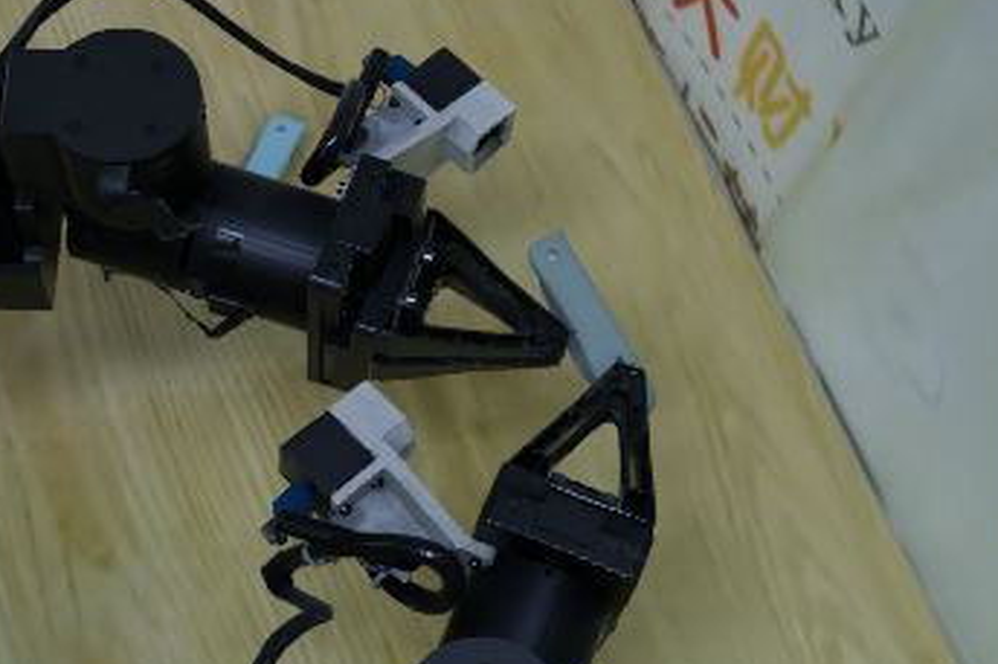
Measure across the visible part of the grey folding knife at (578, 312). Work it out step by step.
Physical span ~ 6.4 cm
Endpoints: (537, 240), (609, 365)
Apparent span = sqrt((609 - 537)**2 + (365 - 240)**2) = 144 px
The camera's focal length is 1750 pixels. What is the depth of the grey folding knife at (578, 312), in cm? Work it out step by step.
Distance = focal length * physical span / apparent span = 1750 * 6.4 / 144 = 77.8 cm
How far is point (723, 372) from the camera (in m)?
0.919
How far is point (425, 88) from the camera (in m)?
0.765
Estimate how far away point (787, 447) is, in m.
0.904
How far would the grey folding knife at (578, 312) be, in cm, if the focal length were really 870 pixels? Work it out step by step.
Distance = focal length * physical span / apparent span = 870 * 6.4 / 144 = 38.7 cm
